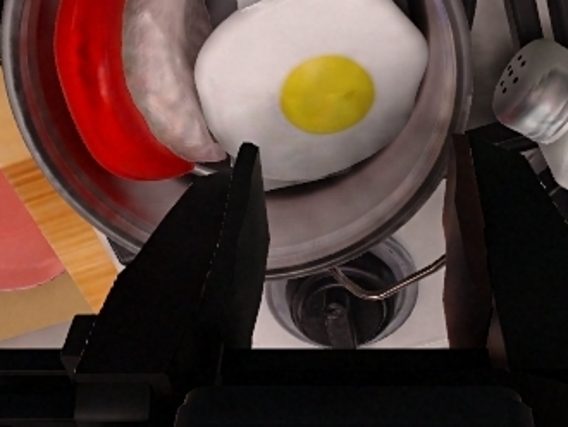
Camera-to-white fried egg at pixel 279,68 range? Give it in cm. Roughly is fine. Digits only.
16
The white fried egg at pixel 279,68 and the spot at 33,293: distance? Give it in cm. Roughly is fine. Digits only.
25
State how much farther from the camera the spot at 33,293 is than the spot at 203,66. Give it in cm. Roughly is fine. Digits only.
21
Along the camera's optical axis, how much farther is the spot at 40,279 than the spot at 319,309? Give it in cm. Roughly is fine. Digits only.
12
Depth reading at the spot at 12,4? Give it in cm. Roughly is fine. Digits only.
14
